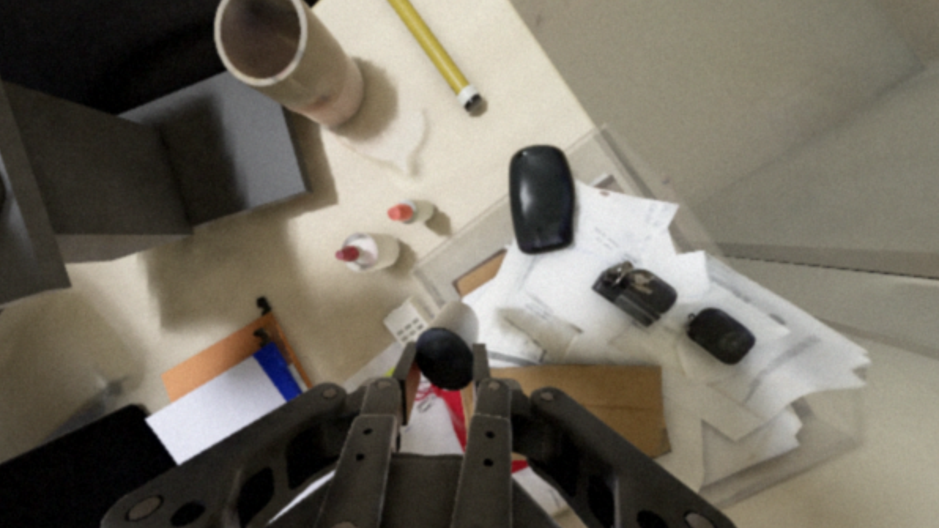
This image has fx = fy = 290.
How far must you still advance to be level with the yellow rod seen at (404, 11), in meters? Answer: 0.223m along the approach axis.
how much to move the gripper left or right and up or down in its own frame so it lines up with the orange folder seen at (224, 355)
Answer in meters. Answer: It's 0.332m left and 0.121m down in the gripper's frame.
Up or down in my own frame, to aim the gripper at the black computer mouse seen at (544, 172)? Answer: In gripper coordinates, pointing straight at the black computer mouse seen at (544, 172) requires the gripper to move up.
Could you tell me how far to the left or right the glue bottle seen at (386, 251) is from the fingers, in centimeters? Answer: It's 8.0cm left.
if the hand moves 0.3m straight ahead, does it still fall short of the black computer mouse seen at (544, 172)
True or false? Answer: false
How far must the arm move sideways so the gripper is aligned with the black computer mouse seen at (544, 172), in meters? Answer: That's 0.082m right.
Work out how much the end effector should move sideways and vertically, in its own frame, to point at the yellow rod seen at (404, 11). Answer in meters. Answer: Move the gripper 0.061m left and 0.297m up.
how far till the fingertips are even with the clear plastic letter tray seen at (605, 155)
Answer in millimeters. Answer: About 169mm along the axis.
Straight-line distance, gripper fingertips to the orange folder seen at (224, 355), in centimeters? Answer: approx 42.4cm
